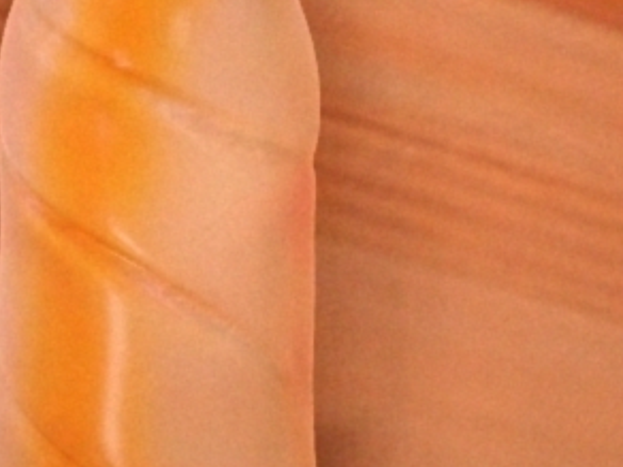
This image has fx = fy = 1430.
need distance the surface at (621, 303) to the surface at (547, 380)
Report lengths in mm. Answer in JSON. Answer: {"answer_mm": 12}
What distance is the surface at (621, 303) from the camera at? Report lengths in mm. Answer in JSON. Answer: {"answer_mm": 160}
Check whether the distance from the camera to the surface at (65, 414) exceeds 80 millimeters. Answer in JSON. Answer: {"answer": true}
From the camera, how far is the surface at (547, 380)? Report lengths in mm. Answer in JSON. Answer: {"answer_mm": 162}
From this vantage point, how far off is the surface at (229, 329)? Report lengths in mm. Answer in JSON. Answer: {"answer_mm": 128}
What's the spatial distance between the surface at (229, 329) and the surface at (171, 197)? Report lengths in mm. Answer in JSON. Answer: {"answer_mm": 14}
